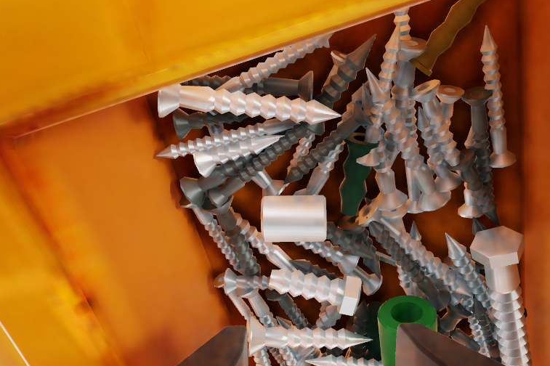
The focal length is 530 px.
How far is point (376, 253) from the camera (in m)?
0.145
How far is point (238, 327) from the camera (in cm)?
10.2
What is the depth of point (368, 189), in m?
0.137
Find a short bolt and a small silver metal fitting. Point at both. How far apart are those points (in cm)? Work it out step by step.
Short bolt: pixel (286, 281), depth ≈ 13.4 cm
Small silver metal fitting: pixel (295, 209), depth ≈ 12.1 cm
Offset across the image ≈ 1.8 cm
Depth offset = 13.4 - 12.1 = 1.3 cm
Straight-line distance = sqrt(offset across the image^2 + depth offset^2) = sqrt(1.8^2 + 1.3^2) = 2.2 cm
